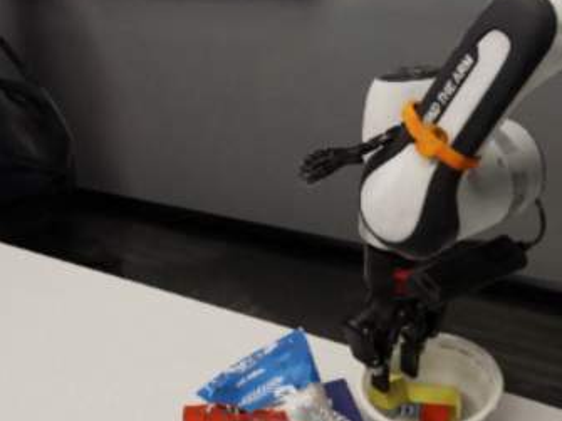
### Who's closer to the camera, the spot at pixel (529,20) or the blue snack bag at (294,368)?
The spot at pixel (529,20), it seems.

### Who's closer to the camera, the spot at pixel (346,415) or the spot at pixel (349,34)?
The spot at pixel (346,415), it seems.

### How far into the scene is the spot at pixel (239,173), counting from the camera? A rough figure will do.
The camera is 9 ft from the spot at pixel (239,173).

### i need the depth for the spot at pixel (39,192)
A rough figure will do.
Maybe 8 ft.

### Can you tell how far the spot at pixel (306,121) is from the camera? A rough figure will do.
It's roughly 8 ft from the lens.

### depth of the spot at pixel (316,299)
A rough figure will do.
It's 8 ft away.

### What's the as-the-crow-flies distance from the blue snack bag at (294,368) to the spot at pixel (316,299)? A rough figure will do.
It comes to 5 ft.

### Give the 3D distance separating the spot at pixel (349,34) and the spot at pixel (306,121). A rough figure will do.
~1 ft

